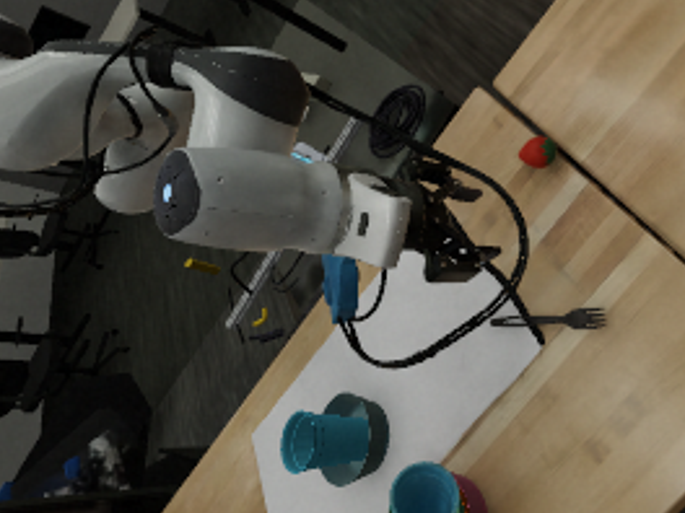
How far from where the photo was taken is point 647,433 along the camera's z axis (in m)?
0.550

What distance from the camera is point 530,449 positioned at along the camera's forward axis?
25.99 inches

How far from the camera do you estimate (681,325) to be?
534 millimetres

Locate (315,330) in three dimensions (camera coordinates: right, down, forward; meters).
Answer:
(-0.027, 0.115, 1.055)

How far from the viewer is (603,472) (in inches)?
22.99

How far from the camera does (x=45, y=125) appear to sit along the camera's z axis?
0.589 metres

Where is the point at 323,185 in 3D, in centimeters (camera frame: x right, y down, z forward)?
(-0.9, -6.8, 49.3)

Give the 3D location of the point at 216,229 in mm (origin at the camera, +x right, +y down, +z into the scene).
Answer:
(-87, -29, 461)

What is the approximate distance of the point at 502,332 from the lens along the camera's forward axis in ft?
2.362

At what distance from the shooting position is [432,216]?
58.1cm

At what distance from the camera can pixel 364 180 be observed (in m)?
0.505

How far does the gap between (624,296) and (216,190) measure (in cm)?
44.8

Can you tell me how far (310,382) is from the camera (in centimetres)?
103.0

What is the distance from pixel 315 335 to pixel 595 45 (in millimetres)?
683
